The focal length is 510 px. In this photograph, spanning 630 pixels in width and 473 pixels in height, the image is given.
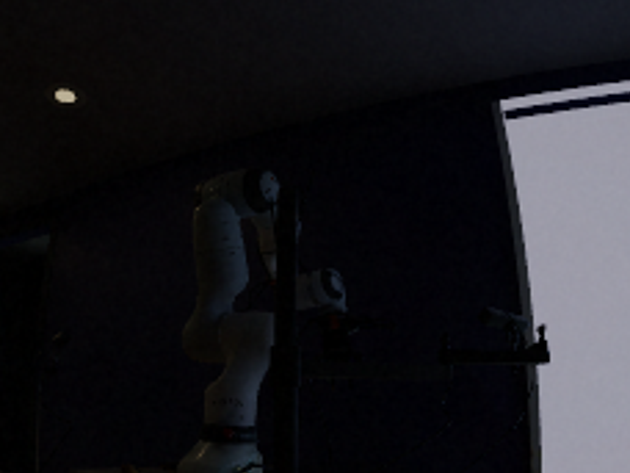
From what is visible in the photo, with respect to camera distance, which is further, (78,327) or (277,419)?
(78,327)

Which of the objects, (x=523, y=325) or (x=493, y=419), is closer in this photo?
(x=523, y=325)

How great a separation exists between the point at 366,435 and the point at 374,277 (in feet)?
1.811

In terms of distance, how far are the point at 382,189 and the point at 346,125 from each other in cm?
34.2

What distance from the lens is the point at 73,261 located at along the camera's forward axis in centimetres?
254.2

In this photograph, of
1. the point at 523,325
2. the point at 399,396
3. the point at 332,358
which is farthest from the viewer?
the point at 399,396

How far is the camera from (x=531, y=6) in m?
1.459

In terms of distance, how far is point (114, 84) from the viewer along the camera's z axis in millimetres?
1863

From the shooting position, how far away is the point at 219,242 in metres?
1.048

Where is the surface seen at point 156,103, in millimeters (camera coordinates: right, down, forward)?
(-657, -553, 2005)

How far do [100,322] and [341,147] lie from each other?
1.407m

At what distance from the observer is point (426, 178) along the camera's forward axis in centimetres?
183.4

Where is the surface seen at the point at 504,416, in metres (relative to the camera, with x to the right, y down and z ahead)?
(0.597, 0.561, 1.463)

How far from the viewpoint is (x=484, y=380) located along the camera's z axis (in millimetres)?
1526

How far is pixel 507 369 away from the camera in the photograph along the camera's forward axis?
150.7cm

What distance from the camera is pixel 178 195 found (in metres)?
2.337

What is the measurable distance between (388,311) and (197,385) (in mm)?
839

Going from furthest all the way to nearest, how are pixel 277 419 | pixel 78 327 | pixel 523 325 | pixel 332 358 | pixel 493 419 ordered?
1. pixel 78 327
2. pixel 493 419
3. pixel 332 358
4. pixel 523 325
5. pixel 277 419

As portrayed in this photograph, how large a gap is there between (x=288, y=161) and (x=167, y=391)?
43.05 inches

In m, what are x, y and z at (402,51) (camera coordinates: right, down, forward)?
(0.307, -0.660, 1.721)

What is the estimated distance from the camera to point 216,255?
1.046m

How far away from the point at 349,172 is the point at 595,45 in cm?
107.0

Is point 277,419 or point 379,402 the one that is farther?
point 379,402
